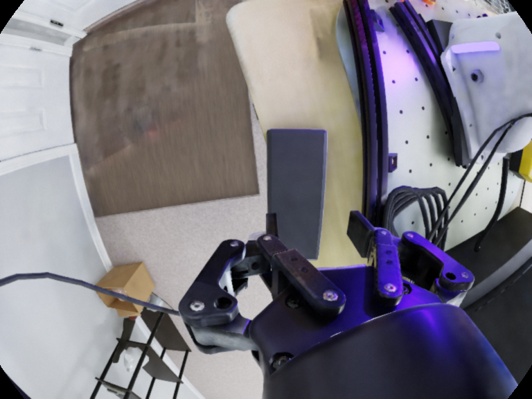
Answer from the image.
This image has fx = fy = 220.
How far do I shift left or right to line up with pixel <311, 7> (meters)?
right: 0.018 meters
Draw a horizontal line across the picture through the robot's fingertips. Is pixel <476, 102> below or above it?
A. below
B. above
B
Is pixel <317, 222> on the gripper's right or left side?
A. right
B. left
A
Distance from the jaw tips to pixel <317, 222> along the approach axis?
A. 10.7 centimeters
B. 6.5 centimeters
B
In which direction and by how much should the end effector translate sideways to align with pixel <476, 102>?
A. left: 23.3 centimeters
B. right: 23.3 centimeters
B
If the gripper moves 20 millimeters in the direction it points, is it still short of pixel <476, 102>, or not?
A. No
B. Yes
B
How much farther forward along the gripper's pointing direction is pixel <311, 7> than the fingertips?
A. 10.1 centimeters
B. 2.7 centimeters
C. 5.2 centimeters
A
